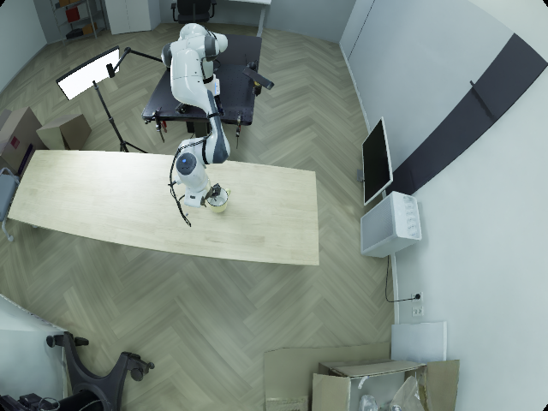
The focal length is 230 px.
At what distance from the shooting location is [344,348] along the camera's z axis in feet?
4.826

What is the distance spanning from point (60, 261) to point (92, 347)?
760 millimetres

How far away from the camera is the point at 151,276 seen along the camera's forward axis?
148.1cm

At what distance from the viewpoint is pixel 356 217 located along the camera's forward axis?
1995 millimetres

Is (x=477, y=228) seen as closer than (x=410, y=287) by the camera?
Yes

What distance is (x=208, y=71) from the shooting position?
41.37 inches

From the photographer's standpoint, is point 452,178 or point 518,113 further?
point 452,178

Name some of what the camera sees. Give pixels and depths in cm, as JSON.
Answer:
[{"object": "white boxy appliance", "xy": [402, 214], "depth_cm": 147.2}, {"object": "open carton", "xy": [436, 379], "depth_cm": 90.2}, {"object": "screen", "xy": [379, 181], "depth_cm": 169.4}, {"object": "light tripod", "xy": [126, 150], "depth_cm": 150.2}]

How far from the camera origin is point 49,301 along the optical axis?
116.3 centimetres

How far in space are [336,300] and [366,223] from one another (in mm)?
679

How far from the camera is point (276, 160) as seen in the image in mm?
2107

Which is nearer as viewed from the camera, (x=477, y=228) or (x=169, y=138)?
(x=477, y=228)

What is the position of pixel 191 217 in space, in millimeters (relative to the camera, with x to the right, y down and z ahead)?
(-379, 53, 1025)

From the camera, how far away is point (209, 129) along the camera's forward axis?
2.051 m

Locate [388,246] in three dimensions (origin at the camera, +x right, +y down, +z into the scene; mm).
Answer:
(850, 303, 1575)

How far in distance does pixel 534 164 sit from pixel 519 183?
14.2 centimetres

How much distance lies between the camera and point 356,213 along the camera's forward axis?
6.595ft

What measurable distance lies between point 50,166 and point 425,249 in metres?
2.651
